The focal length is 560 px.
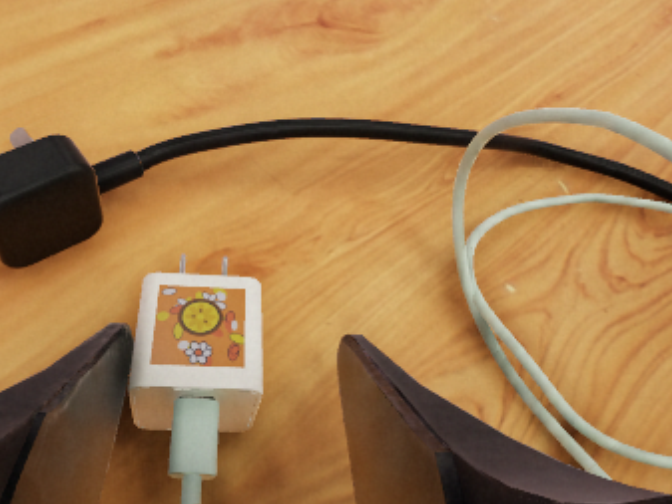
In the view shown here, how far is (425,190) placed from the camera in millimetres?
230

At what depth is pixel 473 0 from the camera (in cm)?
32.8

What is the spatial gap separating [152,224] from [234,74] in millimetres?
93

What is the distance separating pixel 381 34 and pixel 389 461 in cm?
23.7

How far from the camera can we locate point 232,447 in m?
0.156

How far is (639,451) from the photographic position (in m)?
0.182

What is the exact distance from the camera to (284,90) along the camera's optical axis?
24.8cm

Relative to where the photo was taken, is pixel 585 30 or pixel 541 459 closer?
pixel 541 459

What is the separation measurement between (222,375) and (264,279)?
0.059 m

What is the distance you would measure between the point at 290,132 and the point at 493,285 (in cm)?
9.0

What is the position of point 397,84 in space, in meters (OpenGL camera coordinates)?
(0.028, 0.080, -0.267)

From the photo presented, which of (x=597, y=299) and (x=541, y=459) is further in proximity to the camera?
(x=597, y=299)

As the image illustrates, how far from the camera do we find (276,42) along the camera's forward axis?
0.268 meters

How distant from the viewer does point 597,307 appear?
0.703ft

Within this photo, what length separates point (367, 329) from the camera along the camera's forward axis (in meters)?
0.187

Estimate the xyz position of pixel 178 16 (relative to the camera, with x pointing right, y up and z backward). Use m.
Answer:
(-0.079, 0.117, -0.264)

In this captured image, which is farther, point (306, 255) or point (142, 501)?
point (306, 255)
